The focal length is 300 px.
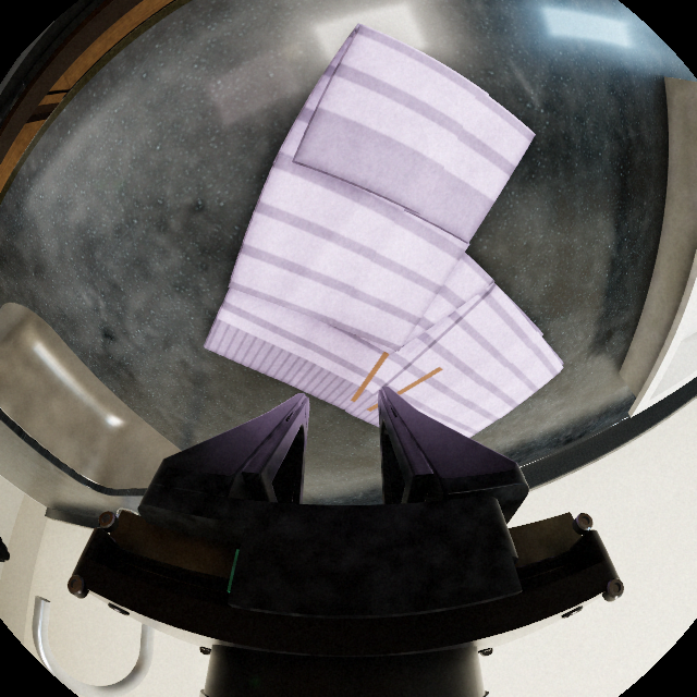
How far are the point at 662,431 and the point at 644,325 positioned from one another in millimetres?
327

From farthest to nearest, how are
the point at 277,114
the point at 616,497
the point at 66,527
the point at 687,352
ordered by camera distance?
the point at 66,527 > the point at 616,497 > the point at 687,352 > the point at 277,114

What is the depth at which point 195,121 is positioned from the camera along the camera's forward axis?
0.115 m

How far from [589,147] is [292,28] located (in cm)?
19.1

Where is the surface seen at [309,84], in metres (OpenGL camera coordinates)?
(-0.019, 0.131, -0.110)

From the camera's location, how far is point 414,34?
3.59 inches

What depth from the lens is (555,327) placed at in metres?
0.224

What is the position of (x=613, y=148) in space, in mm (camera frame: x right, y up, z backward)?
(185, 139, -120)

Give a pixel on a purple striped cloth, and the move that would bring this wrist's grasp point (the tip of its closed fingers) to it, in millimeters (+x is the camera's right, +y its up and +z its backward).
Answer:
[383, 211], offset (19, 93, -19)

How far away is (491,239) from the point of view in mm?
172

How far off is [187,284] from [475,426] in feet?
0.944

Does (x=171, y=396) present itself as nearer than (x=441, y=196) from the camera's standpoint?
No

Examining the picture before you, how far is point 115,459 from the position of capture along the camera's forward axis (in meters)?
0.531

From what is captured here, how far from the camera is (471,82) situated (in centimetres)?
10.4

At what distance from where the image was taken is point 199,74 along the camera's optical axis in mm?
97

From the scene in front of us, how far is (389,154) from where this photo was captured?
0.125 meters

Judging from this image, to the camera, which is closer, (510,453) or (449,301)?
(449,301)

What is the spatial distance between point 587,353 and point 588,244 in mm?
134
